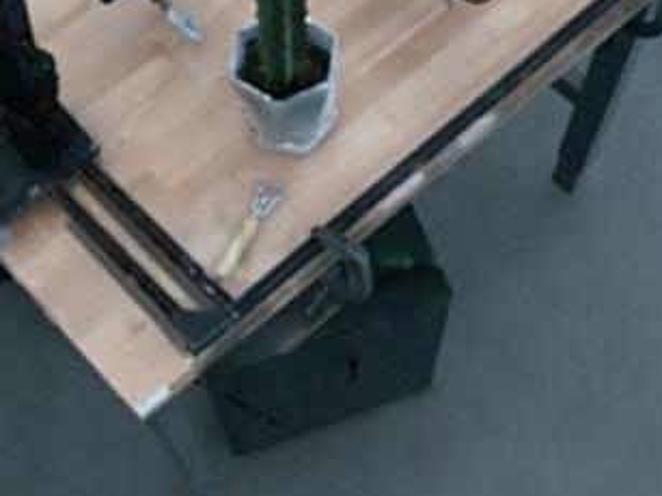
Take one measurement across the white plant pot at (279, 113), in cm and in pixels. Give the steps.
Real size: about 13.3 cm
Opposite edges: (233, 88), (335, 85)
Size in the image = sqrt((335 - 233)^2 + (88 - 85)^2) = 102 px
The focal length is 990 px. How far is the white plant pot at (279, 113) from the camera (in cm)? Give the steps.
Distance = focal length * real size / size in the image = 990 * 13.3 / 102 = 129.1 cm
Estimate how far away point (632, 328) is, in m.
2.14
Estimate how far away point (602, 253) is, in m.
2.22
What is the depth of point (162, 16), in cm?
147.7
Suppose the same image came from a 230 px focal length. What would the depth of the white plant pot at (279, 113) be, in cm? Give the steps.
Distance = focal length * real size / size in the image = 230 * 13.3 / 102 = 30.0 cm
